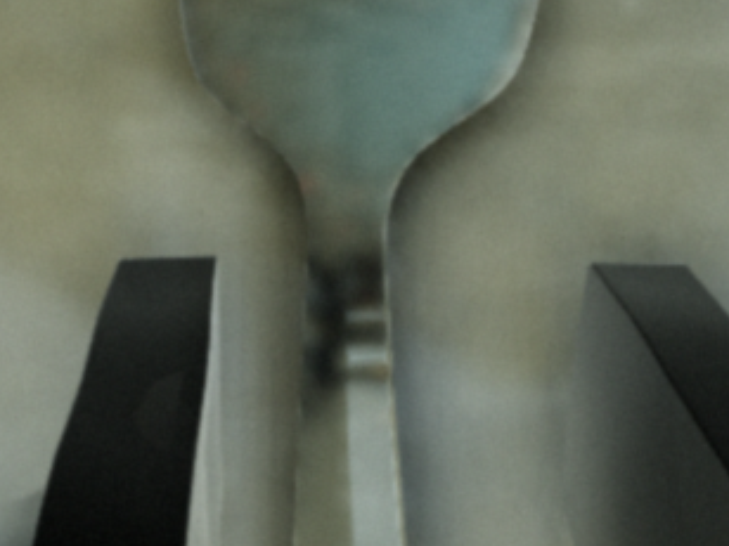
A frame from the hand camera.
Q1. What distance separates the surface at (200, 353) from the camera?
A1. Measured from the camera, the surface at (200, 353) is 6.9 cm away.

Q2. Tell me the distance between the camera and the silver fork near (308, 29).
A2. The scene depth at the silver fork near (308, 29) is 9.3 cm.

Q3. Who is nearer to the camera, the surface at (654, 393) or the surface at (498, 31)?
A3. Between the surface at (654, 393) and the surface at (498, 31), the one closer to the camera is the surface at (654, 393).

Q4. Report the depth value at the surface at (403, 235).
A4. The distance between the lens and the surface at (403, 235) is 10.2 cm.

Q5. Find the real distance, not the image one, between the surface at (200, 36) and the silver fork near (308, 29).
A5. distance from the surface at (200, 36) to the silver fork near (308, 29) is roughly 0.9 cm

Q6. From where this photo was taken, how far away is the surface at (200, 36)?
A6. The photo places the surface at (200, 36) at a depth of 9.4 cm.

